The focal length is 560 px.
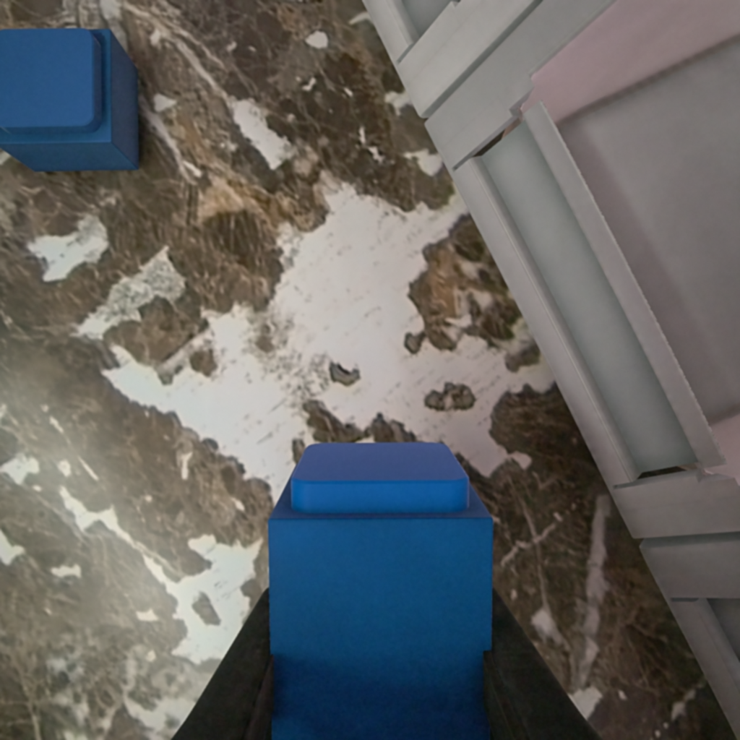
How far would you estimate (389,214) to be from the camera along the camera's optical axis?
0.565 feet

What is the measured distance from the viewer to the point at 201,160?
172 mm

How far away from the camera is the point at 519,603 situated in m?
0.168

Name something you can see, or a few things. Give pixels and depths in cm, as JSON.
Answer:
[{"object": "blue toy brick", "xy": [66, 120], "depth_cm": 14.8}]

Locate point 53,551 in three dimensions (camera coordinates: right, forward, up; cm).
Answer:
(-9.4, 16.6, -5.4)

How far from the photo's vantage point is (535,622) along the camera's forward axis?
167mm

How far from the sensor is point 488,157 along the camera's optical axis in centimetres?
14.0

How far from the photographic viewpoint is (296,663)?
80 mm

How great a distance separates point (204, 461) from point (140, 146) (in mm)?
98

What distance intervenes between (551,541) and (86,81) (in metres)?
0.184

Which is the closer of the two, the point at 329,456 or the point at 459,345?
the point at 329,456

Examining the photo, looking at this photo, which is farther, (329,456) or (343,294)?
(343,294)

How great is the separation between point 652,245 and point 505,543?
0.332ft

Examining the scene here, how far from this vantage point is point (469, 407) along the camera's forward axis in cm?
17.0

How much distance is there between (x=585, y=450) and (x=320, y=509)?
0.115 meters

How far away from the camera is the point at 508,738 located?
68 mm

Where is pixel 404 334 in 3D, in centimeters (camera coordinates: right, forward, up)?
(1.0, 17.1, 1.1)
